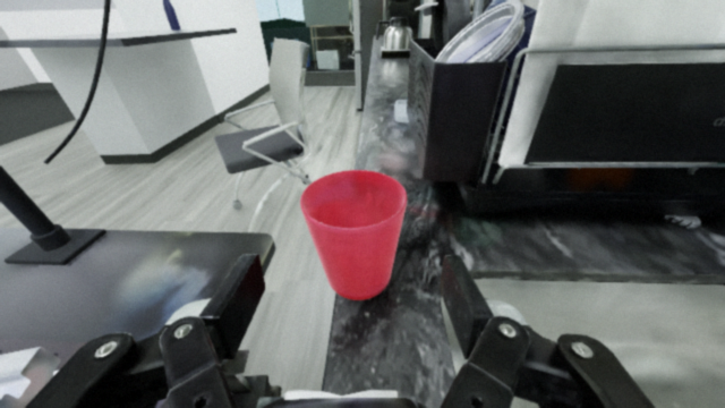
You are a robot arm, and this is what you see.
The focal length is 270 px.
**How far should the hand move laterally to line up with the red cup at x=342, y=235? Give it in cm.**
Left by 0.7 cm

**I want to know the distance between the gripper fingertips and the clear lid at x=501, y=27. Give it in cm.**
~24.4 cm

**Work out how far the gripper fingertips are from pixel x=18, y=211. Give it in cm.**
~41.1 cm

**Which of pixel x=528, y=27 and pixel x=262, y=390 has the smaller distance to the fingertips?**
Pixel x=262, y=390

**What is the projected distance from the fingertips to the red cup at x=342, y=235 along the approach direction? Give it in cm.**
~2.5 cm

